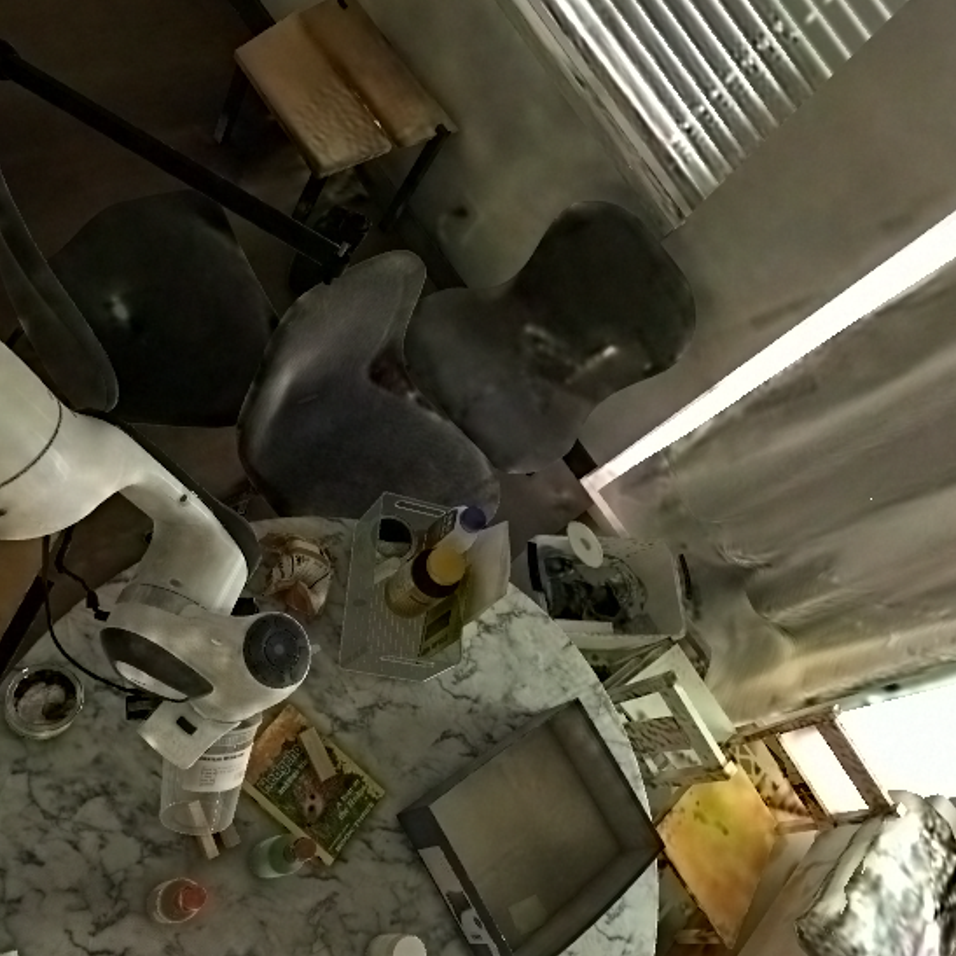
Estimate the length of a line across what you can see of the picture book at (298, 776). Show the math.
True size ≈ 18.9 cm
Opposite edges: (257, 739), (356, 828)
Apparent size = sqrt((356 - 257)^2 + (828 - 739)^2) = 133 px
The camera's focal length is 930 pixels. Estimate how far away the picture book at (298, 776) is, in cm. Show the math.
Depth = focal length * true size / apparent size = 930 * 18.9 / 133 = 132.2 cm
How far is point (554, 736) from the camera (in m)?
1.55
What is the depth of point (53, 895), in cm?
112.4
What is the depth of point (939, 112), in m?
1.68
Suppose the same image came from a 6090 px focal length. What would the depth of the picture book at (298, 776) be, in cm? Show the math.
Depth = focal length * true size / apparent size = 6090 * 18.9 / 133 = 865.4 cm
